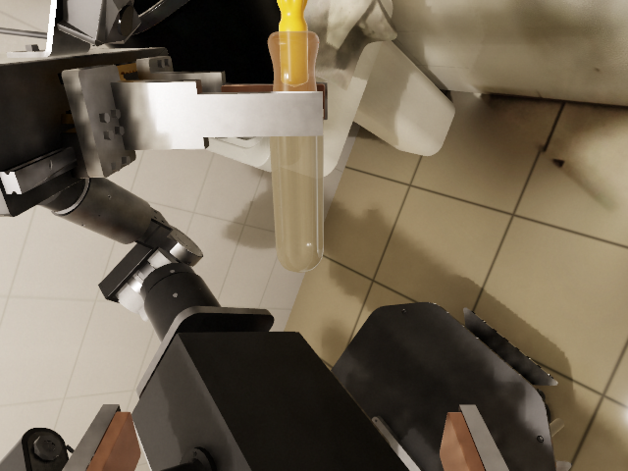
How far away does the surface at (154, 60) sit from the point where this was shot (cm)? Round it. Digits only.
19
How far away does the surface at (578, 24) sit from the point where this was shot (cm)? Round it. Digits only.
82
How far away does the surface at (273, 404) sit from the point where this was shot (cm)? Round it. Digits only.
55
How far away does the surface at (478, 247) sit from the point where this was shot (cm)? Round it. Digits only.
128
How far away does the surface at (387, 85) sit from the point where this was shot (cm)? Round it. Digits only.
112
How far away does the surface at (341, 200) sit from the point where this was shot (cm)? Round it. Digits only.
165
